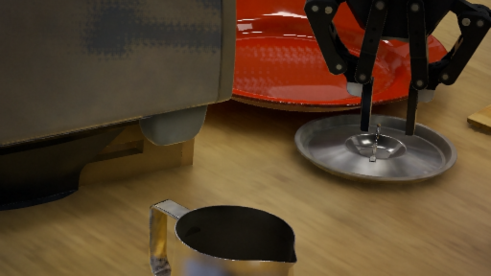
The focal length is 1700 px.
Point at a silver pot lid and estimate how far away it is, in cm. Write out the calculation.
Position in the image: (399, 166)
Edges: (294, 140), (457, 157)
Apparent span = √((457 − 294)² + (157 − 140)²) = 164 px
Physical span ≈ 12.0 cm
Depth = focal length × physical span ÷ apparent span = 1700 × 12.0 ÷ 164 = 124.4 cm
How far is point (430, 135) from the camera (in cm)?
129.6
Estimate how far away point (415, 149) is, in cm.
126.7
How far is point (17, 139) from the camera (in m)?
1.077
